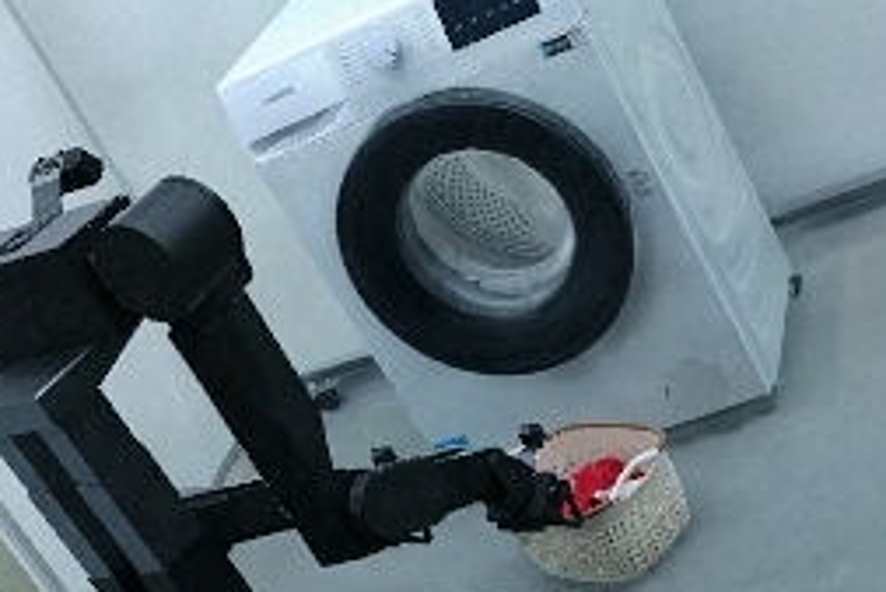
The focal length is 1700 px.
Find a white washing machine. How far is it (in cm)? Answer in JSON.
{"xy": [450, 106], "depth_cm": 255.1}
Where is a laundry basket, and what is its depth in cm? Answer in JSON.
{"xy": [646, 446], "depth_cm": 266.4}
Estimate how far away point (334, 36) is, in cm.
259.1
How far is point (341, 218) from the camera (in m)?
2.70
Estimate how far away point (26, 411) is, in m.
1.81
